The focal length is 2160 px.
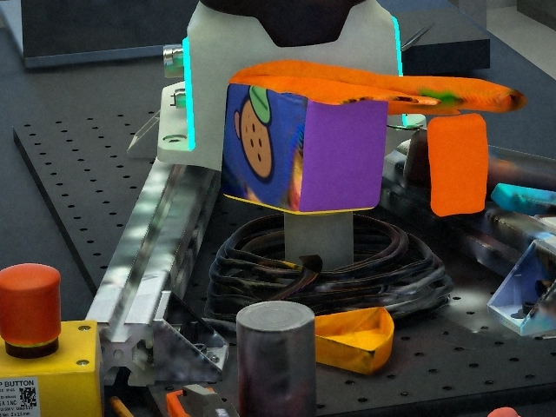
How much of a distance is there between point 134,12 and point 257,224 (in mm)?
576

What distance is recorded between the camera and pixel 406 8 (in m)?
2.095

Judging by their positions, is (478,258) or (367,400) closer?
(367,400)

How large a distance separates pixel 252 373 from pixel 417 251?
0.230m

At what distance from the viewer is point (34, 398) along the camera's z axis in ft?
3.856

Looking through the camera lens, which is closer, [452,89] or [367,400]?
[367,400]

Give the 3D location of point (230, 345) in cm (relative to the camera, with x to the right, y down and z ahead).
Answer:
(-2.9, 8.3, 130.7)

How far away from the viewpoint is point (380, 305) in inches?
53.53

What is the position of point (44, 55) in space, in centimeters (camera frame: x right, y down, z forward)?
(-20.8, -13.7, 192.7)

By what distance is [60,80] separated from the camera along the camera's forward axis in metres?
1.900

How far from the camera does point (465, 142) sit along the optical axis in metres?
1.366

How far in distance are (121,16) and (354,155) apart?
25.76 inches

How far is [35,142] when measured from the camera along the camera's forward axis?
1692 millimetres

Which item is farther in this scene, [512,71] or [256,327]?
[512,71]

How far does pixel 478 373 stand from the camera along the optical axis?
4.125 feet

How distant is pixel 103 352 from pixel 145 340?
0.133ft

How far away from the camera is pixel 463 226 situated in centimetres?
144.6
